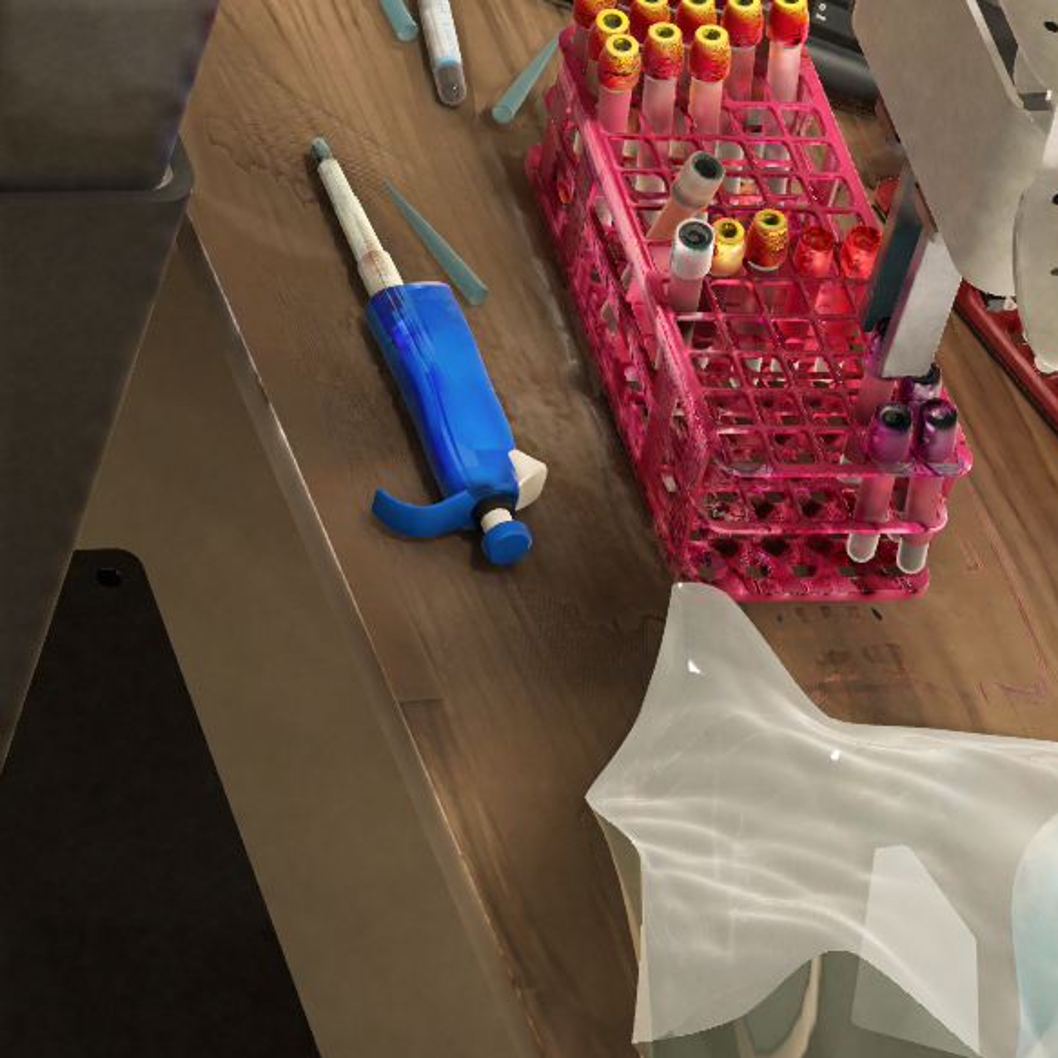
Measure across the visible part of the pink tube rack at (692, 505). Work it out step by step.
Real size ≈ 10.6 cm
Opposite edges: (597, 364), (846, 274)
Size in pixels = sqrt((846 - 597)^2 + (364 - 274)^2) = 265 px
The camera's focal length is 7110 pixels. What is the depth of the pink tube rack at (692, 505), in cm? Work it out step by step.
Depth = focal length * real size / size in pixels = 7110 * 10.6 / 265 = 284.4 cm
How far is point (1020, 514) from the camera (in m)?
2.812
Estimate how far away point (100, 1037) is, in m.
3.133
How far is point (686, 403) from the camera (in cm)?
270.0
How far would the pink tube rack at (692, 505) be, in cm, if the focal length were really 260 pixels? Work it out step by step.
Depth = focal length * real size / size in pixels = 260 * 10.6 / 265 = 10.4 cm
